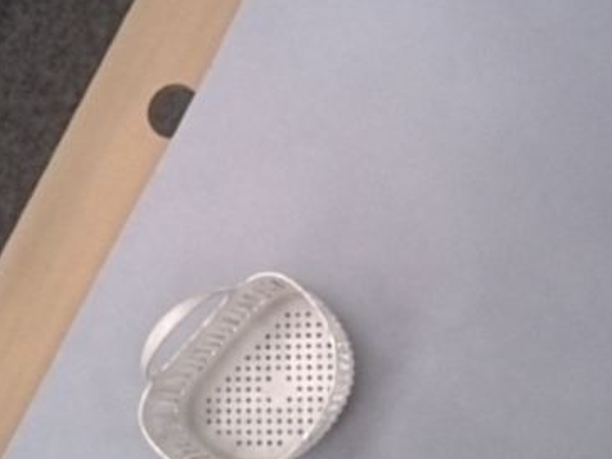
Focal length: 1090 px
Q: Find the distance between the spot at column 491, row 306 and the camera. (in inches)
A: ~34.0 inches
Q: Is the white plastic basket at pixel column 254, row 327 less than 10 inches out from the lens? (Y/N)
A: N
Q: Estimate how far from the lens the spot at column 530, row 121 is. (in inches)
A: ~34.6 inches
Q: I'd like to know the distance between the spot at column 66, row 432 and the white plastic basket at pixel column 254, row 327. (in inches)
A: ~7.4 inches
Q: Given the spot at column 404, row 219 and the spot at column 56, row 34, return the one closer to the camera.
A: the spot at column 404, row 219
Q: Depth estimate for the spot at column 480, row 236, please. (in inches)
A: ~34.4 inches
